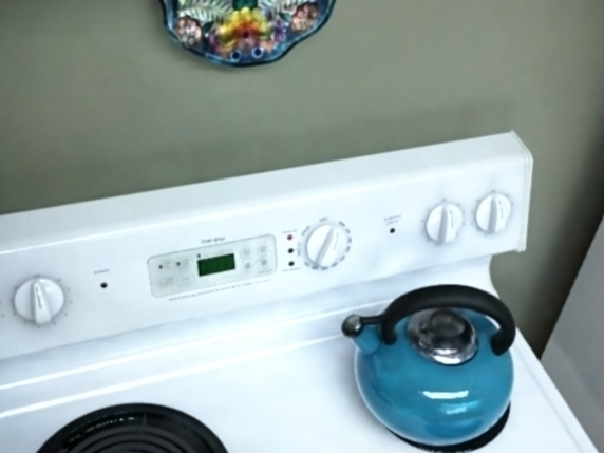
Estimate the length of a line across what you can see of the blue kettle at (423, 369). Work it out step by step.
Physical size ≈ 19.4 cm
Edges: (359, 390), (513, 342)
Size in pixels = √((513 − 359)² + (390 − 342)²) = 161 px
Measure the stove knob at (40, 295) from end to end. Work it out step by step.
Physical size ≈ 5.2 cm
Edges: (22, 316), (54, 281)
Size in pixels = √((54 − 22)² + (316 − 281)²) = 47 px
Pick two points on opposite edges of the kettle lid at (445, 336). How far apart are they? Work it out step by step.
Physical size ≈ 8.6 cm
Edges: (408, 336), (478, 336)
Size in pixels = 478 − 408 = 70 px
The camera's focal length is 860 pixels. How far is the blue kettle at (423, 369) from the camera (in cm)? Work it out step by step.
Distance from the camera = focal length × physical size ÷ size in pixels = 860 × 19.4 ÷ 161 = 103.6 cm
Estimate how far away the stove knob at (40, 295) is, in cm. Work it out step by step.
Distance from the camera = focal length × physical size ÷ size in pixels = 860 × 5.2 ÷ 47 = 95.1 cm
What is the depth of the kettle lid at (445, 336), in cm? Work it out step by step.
Distance from the camera = focal length × physical size ÷ size in pixels = 860 × 8.6 ÷ 70 = 105.7 cm
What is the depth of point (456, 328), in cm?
101.5
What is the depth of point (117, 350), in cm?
109.8
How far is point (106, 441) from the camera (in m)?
1.020
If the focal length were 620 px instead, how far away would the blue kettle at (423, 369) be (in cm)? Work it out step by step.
Distance from the camera = focal length × physical size ÷ size in pixels = 620 × 19.4 ÷ 161 = 74.7 cm
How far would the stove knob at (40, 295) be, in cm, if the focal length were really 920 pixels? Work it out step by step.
Distance from the camera = focal length × physical size ÷ size in pixels = 920 × 5.2 ÷ 47 = 101.8 cm
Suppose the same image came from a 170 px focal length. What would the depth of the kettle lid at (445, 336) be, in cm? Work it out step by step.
Distance from the camera = focal length × physical size ÷ size in pixels = 170 × 8.6 ÷ 70 = 20.9 cm
